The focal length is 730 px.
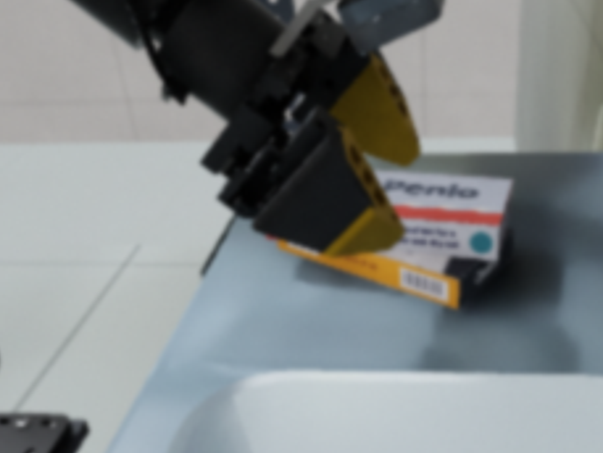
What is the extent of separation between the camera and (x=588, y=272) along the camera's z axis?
18.19 inches

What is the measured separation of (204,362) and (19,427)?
0.751 ft

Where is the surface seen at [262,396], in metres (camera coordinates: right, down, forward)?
(-0.016, 0.072, 0.305)

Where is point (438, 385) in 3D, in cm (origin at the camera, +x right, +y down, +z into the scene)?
(5.7, 6.6, 29.2)

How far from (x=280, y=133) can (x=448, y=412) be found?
0.145 m

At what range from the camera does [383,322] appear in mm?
439

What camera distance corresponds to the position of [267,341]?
43.6cm

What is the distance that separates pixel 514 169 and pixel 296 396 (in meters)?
0.379

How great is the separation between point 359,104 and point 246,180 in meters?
0.107

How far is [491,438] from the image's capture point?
0.961ft

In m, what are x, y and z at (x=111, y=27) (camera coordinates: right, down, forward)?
(-0.087, -0.092, 0.363)

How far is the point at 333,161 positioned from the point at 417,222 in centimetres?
15.0

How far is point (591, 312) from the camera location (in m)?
0.424

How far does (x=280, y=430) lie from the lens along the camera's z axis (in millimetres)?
309

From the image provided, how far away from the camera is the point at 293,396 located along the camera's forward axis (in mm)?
306

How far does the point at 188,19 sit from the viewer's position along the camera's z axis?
0.348 meters

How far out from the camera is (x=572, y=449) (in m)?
0.286
